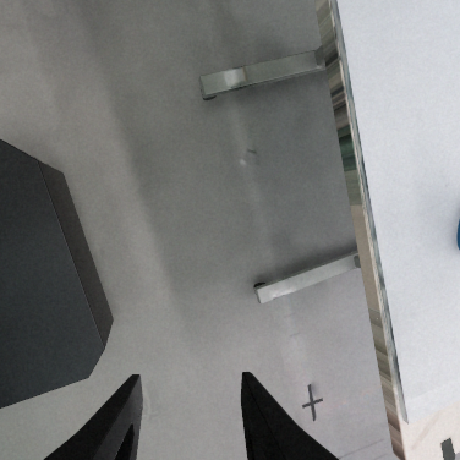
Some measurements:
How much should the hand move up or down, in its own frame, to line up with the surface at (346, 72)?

Up: 6.5 in.

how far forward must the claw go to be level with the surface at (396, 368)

9.5 in.

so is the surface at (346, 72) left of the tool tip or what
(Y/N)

N.

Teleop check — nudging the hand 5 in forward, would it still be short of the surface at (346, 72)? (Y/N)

Y.

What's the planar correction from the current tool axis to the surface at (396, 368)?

Right: 11.6 in, down: 8.8 in.

